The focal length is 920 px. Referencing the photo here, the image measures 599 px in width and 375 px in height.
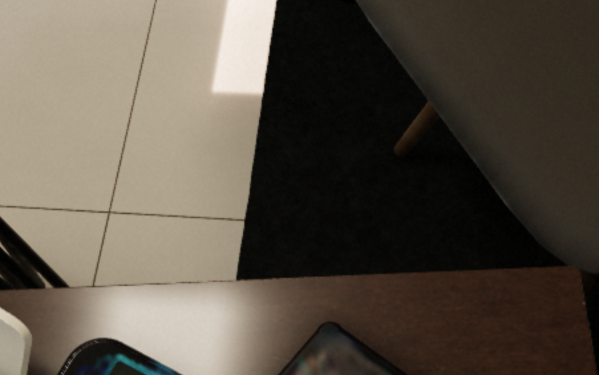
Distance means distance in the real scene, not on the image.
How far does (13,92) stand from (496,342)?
117.9cm

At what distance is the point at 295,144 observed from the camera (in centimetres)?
137.3

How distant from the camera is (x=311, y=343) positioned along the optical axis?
1.470ft

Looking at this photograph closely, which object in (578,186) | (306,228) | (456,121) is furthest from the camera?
(306,228)

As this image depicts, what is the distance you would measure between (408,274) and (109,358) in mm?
155

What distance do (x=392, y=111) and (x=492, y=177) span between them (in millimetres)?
570

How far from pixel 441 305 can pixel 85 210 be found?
0.97 m

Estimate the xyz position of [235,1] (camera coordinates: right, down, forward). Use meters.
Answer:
(-0.104, -0.303, 1.516)

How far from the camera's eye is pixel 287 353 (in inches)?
18.14

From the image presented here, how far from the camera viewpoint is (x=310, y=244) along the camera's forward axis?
129.5 centimetres

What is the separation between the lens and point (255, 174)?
4.446 ft

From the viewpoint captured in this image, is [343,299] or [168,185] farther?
[168,185]

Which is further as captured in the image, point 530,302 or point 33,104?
point 33,104

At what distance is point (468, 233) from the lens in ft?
4.20

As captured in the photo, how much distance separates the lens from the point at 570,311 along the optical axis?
45.7 centimetres

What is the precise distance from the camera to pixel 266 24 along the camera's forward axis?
1488 millimetres

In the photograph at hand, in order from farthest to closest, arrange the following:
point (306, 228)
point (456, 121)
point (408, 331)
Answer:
point (306, 228)
point (456, 121)
point (408, 331)

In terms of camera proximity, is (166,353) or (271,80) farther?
(271,80)

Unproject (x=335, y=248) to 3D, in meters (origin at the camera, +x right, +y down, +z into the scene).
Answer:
(0.050, 0.085, 1.289)

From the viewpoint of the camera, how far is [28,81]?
4.850 ft

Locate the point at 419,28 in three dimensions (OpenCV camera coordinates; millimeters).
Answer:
(115, -152, 887)

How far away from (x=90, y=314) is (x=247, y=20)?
42.11 inches
